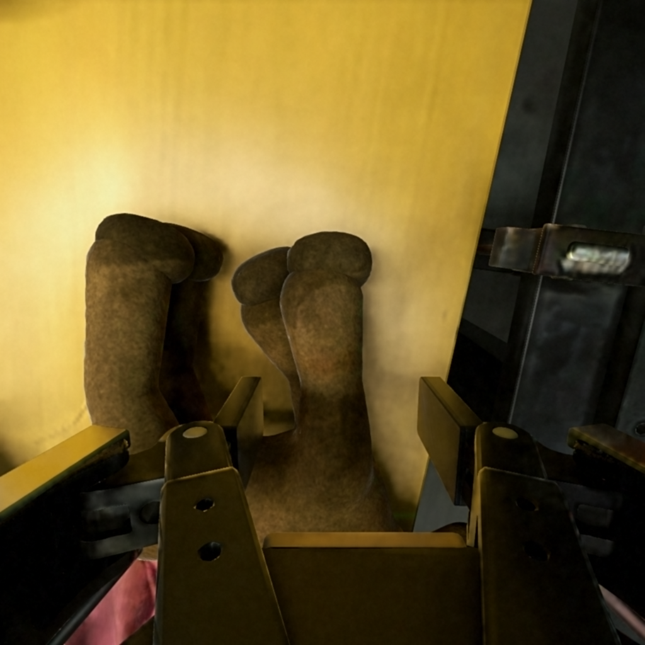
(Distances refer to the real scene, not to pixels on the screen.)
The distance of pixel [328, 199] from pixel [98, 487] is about 12.9 cm.
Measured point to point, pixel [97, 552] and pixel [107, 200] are 14.2 cm apart.
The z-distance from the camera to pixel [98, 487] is 7.0 cm.
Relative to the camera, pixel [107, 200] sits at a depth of 15.9 cm.
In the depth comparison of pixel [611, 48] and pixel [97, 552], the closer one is pixel [97, 552].
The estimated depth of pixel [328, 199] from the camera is 15.6 cm.
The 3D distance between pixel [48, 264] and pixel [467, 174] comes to 19.1 cm.
